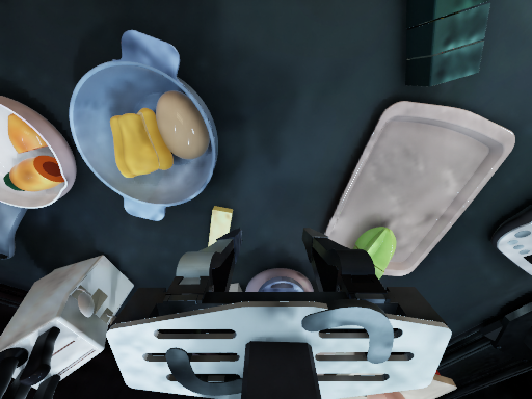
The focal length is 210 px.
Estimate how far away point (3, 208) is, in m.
0.238
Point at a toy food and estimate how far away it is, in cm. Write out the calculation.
Position in the image: (140, 128)
Endpoints: (131, 113), (148, 173)
Apparent span = sqrt((148 - 131)**2 + (173 - 113)**2) = 62 px
True span ~ 5.4 cm
Depth = focal length * true span / apparent span = 210 * 5.4 / 62 = 18.3 cm
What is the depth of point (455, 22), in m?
0.151
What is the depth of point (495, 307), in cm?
37.0
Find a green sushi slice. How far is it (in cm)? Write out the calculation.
Position in the image: (424, 45)
Endpoints: (444, 17), (453, 48)
Apparent span = sqrt((453 - 444)**2 + (48 - 17)**2) = 32 px
True span ~ 2.3 cm
Depth = focal length * true span / apparent span = 210 * 2.3 / 32 = 15.1 cm
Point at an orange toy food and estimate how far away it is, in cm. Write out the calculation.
Position in the image: (33, 171)
Endpoints: (28, 158), (37, 191)
Apparent span = sqrt((37 - 28)**2 + (191 - 158)**2) = 34 px
True span ~ 3.4 cm
Depth = focal length * true span / apparent span = 210 * 3.4 / 34 = 21.0 cm
